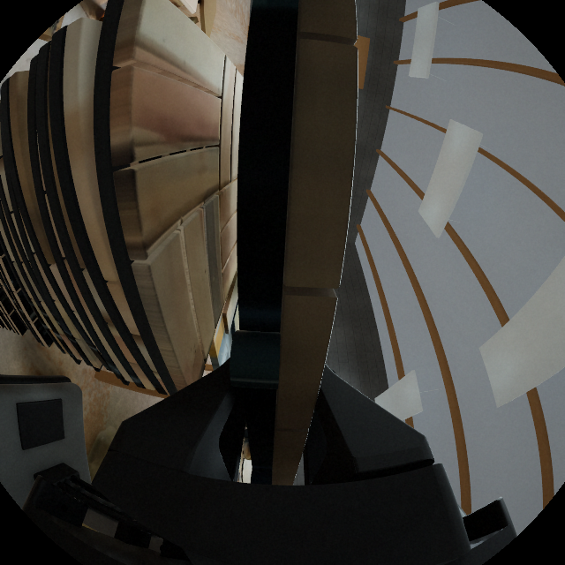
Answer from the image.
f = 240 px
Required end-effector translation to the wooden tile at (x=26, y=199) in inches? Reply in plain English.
To bring the fingertips to the wooden tile at (x=26, y=199), the gripper must move 7in to the left, 4in up and 0in forward.

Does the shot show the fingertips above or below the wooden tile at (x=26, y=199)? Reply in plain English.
In the shot, the fingertips are below the wooden tile at (x=26, y=199).

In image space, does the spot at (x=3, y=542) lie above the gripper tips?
No.

